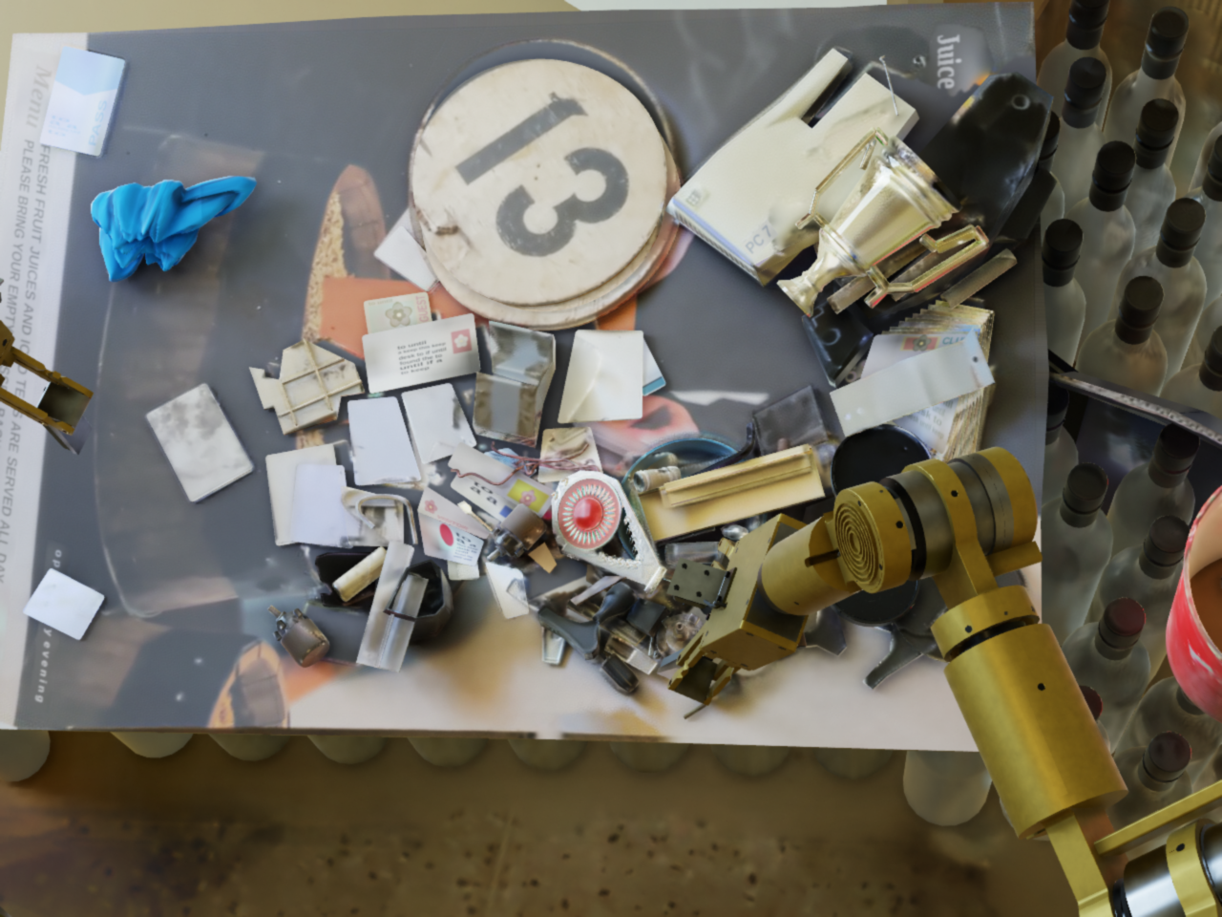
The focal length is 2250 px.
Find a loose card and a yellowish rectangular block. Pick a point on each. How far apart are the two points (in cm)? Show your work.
Loose card: at (359, 536), depth ≈ 173.6 cm
Yellowish rectangular block: at (778, 473), depth ≈ 168.7 cm
Gap across the image ≈ 32.4 cm
Depth gap = 173.6 − 168.7 = 4.9 cm
Total distance = √(gap across the image² + depth gap²) = √(32.4² + 4.9²) = 32.8 cm
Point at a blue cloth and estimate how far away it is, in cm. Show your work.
Position in the image: (161, 206)
Edge pixels: (99, 237), (236, 208)
Size in pixels = √((236 − 99)² + (237 − 208)²) = 140 px
True size ≈ 11.4 cm
Depth = focal length × true size / size in pixels = 2250 × 11.4 / 140 = 183.2 cm
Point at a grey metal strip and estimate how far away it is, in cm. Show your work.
Position in the image: (897, 379)
Edge pixels: (837, 414), (984, 355)
Size in pixels = √((984 − 837)² + (414 − 355)²) = 158 px
True size ≈ 11.8 cm
Depth = focal length × true size / size in pixels = 2250 × 11.8 / 158 = 168.0 cm
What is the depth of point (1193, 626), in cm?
155.0
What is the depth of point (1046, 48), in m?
2.025
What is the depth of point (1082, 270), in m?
1.959
